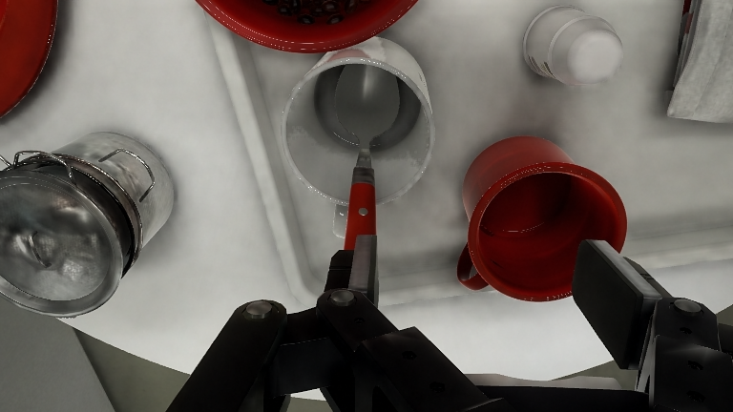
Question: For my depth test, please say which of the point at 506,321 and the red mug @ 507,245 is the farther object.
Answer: point at 506,321

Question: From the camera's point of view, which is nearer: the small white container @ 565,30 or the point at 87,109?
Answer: small white container @ 565,30

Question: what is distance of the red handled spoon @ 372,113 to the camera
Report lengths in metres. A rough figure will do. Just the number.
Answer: 0.33

